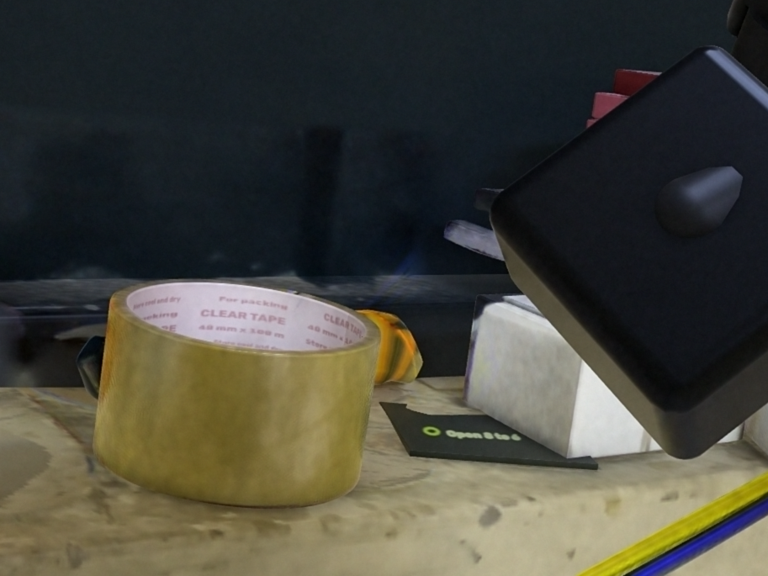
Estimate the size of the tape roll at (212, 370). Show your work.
Physical size ≈ 8.5 cm
Edge pixels: (101, 374), (369, 413)
Apparent size = sqrt((369 - 101)^2 + (413 - 374)^2) = 271 px
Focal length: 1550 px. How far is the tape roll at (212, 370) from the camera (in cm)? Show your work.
Distance from the camera = focal length * physical size / apparent size = 1550 * 8.5 / 271 = 48.6 cm
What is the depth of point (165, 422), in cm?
47.1
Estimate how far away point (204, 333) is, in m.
0.54
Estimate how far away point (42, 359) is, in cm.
56.0
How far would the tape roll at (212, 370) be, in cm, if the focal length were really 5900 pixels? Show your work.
Distance from the camera = focal length * physical size / apparent size = 5900 * 8.5 / 271 = 185.1 cm
